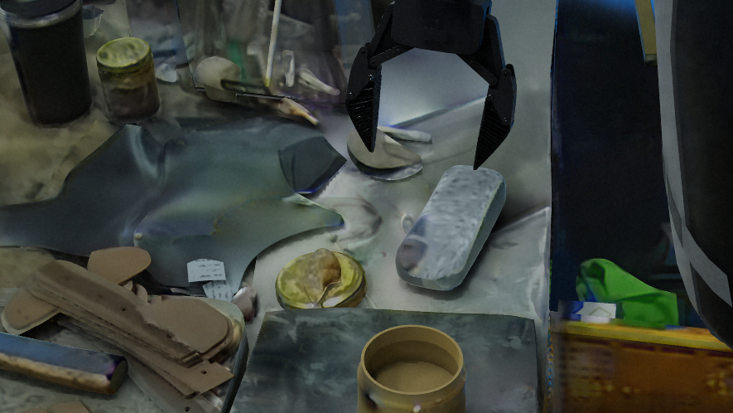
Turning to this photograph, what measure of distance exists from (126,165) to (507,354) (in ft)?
1.530

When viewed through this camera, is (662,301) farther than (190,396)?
Yes

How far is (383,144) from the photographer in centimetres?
162.6

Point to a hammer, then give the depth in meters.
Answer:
(90, 366), 1.338 meters

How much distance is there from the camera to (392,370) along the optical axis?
129.7cm

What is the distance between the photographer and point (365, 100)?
146.3 centimetres

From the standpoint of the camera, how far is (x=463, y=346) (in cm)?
137.6

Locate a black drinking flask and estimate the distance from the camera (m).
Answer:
(49, 69), 1.683 m

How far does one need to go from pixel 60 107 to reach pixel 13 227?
17.6 centimetres

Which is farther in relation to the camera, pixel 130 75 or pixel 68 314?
pixel 130 75

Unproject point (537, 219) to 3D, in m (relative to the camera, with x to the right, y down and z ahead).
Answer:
(0.162, 0.012, 1.537)

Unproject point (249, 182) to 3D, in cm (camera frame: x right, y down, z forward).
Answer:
(-11.4, -2.3, 159.0)

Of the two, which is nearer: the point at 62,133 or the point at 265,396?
the point at 265,396

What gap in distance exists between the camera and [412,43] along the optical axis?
142.6cm

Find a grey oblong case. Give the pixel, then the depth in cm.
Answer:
(468, 217), 148.3 cm

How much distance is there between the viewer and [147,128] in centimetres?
171.9

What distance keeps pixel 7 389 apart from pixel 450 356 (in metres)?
0.377

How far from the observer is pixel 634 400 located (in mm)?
2097

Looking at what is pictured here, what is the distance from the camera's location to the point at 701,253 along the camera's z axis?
918 millimetres

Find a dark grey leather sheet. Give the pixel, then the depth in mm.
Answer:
[257, 205], 1563 mm

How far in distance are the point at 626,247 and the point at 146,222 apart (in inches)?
49.39
